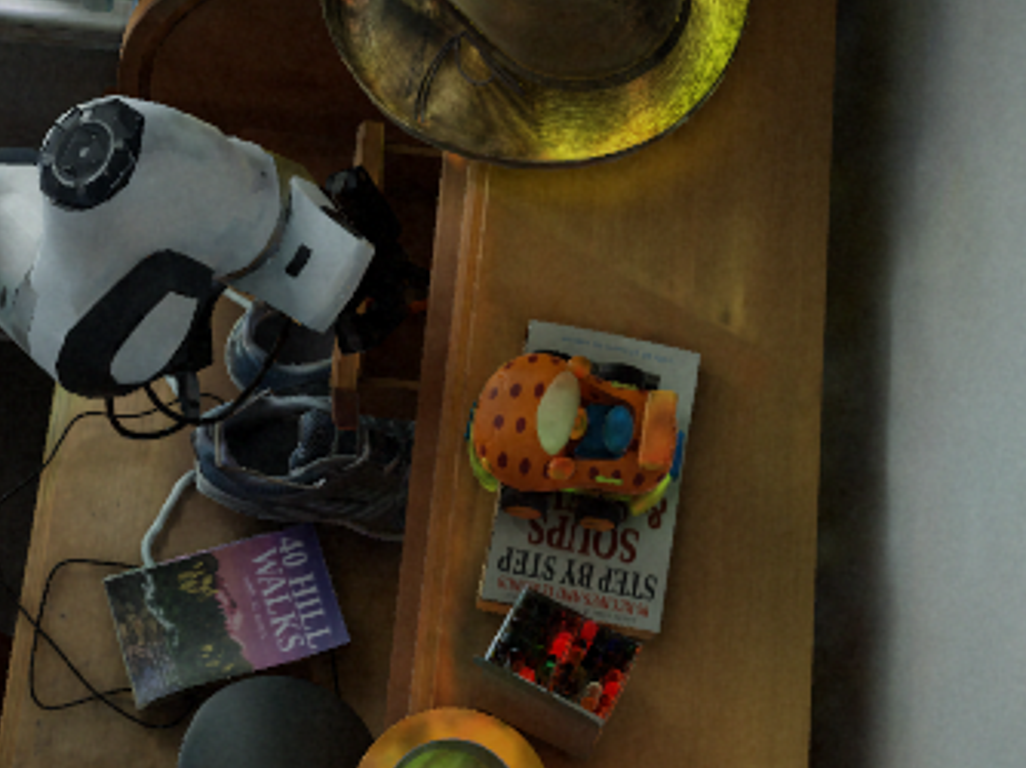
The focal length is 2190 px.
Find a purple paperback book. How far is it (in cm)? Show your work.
Pixel: (216, 619)
Edges: (119, 644), (331, 581)
Apparent size = √((331 - 119)² + (644 - 581)²) = 221 px
Real size ≈ 16.8 cm
Distance = focal length · real size / apparent size = 2190 · 16.8 / 221 = 166.5 cm
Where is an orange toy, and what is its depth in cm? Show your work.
Pixel: (539, 450)
Edges: (467, 422), (681, 458)
Apparent size = √((681 - 467)² + (458 - 422)²) = 217 px
Real size ≈ 12.7 cm
Distance = focal length · real size / apparent size = 2190 · 12.7 / 217 = 128.2 cm
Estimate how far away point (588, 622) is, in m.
1.202
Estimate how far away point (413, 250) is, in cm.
163.7
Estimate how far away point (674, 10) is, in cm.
134.8
